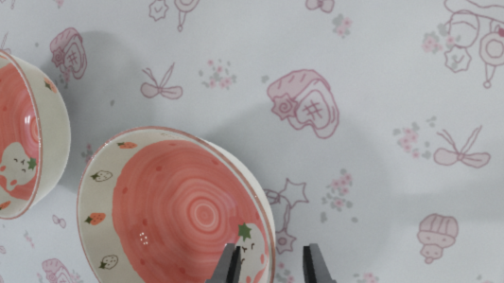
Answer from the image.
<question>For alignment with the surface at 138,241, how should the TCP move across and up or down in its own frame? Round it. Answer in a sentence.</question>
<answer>Aligning the claw with the surface at 138,241 in the gripper's frame takes 9 centimeters to the left and 2 centimeters down.</answer>
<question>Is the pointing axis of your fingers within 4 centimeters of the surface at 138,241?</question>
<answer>no</answer>
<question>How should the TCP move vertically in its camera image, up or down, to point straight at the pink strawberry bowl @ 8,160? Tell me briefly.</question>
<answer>Up, as the camera sees it.</answer>
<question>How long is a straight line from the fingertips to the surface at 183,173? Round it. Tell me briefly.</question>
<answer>About 9 centimeters from the surface at 183,173.</answer>
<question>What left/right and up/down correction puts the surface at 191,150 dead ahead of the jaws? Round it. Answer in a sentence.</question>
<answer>Go 5 centimeters to the left and 5 centimeters up.</answer>
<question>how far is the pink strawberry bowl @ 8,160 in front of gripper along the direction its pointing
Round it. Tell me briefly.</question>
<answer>Approximately 10 centimeters.</answer>
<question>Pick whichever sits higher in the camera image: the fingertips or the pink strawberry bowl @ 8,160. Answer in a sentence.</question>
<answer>In the camera image, the pink strawberry bowl @ 8,160 appears higher than the fingertips.</answer>
